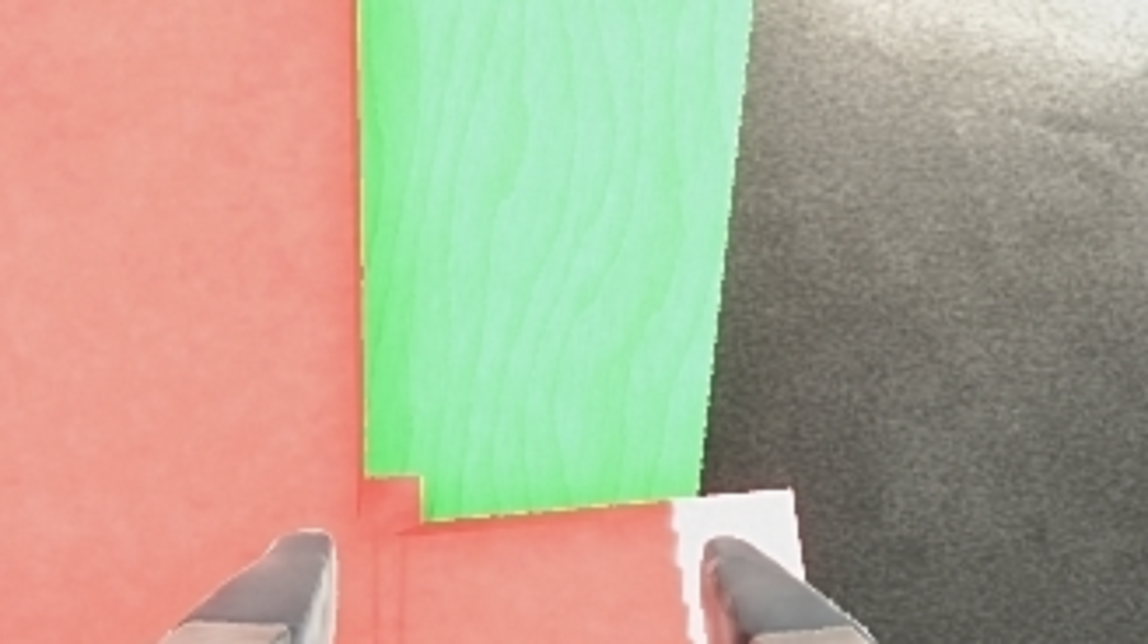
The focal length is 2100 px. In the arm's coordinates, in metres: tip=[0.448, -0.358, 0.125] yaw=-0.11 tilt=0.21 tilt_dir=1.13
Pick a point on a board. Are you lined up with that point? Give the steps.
Board: pixel (498, 246)
Spot straight below the gripper: (470, 455)
Offset right in the picture ~ 0.003 m
Offset up in the picture ~ 0.027 m
Picture right, in the arm's axes = (cos(yaw), sin(yaw)) = (cos(-0.11), sin(-0.11)) = (0.994, -0.110)
Picture up, in the arm's axes = (-sin(yaw), cos(yaw)) = (0.110, 0.994)
Move = offset right * picture right + offset up * picture up = 0.003 * (0.994, -0.110) + 0.027 * (0.110, 0.994) = (0.006, 0.027) m
Target = tip + move = (0.448, -0.358) + (0.006, 0.027) = (0.454, -0.331) m
Length of the move = sqrt(0.006**2 + 0.027**2) = 0.028 m
Lined up (within 0.02 m)? 0.028 >= 0.02, so no
